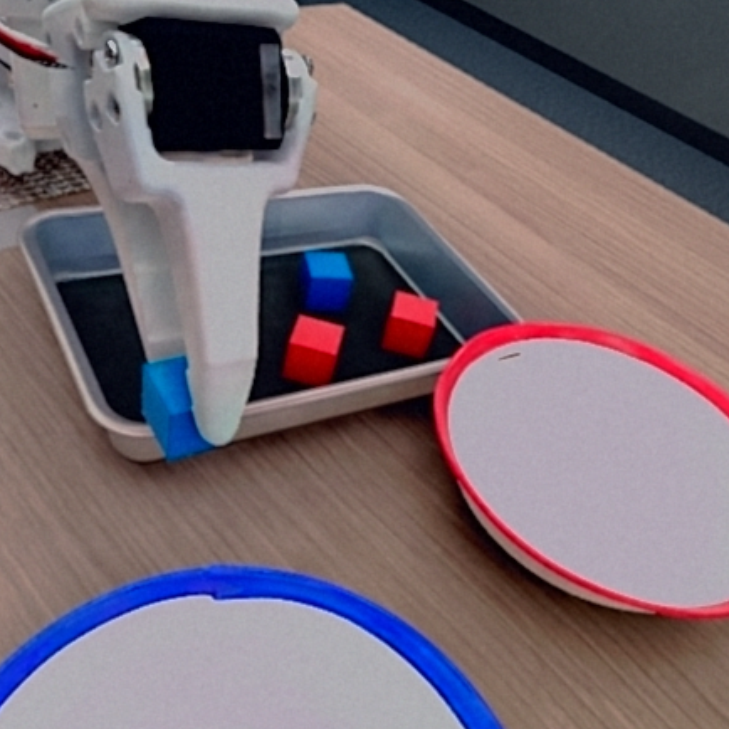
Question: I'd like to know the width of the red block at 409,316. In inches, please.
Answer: 0.8

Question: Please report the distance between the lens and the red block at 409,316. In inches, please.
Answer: 12.5

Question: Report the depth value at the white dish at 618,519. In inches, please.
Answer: 11.0

